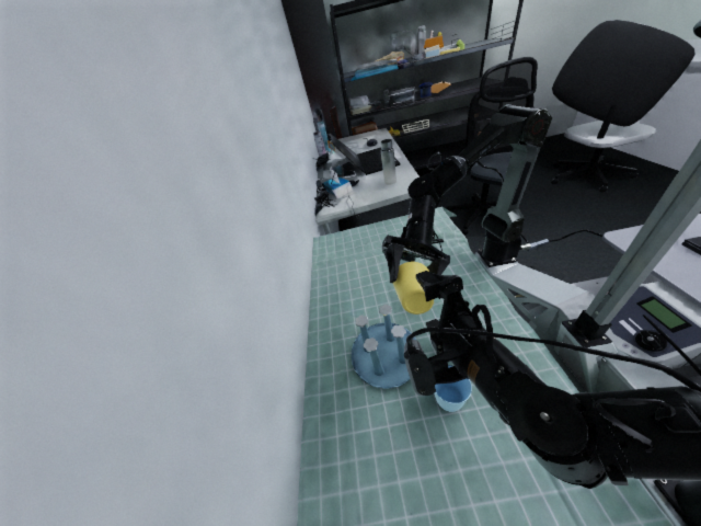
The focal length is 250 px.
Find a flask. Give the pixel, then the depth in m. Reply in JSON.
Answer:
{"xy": [388, 150], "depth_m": 1.281}

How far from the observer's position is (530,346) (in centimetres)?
59.6

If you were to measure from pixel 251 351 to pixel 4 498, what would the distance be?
0.944 feet

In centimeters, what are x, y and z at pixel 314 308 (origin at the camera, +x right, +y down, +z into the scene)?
(-12.0, 15.4, 82.8)

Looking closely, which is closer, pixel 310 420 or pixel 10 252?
pixel 10 252

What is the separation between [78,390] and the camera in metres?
0.183

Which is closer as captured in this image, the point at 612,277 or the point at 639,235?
the point at 639,235

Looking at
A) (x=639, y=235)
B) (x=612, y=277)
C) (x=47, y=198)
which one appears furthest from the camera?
(x=612, y=277)

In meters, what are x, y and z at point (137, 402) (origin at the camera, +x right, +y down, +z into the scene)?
(-0.194, 0.127, 0.223)

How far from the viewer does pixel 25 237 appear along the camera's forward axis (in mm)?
172

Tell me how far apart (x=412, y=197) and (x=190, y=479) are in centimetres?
57.0

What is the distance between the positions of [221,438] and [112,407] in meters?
0.158

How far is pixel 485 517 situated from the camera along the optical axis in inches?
16.21

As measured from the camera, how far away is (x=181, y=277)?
305 millimetres

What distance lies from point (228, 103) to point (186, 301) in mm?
475

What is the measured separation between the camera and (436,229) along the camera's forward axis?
3.304 feet

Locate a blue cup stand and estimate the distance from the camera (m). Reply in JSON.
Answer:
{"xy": [388, 363], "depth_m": 0.636}

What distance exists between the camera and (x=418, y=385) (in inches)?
12.60

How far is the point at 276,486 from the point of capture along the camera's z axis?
0.416 metres
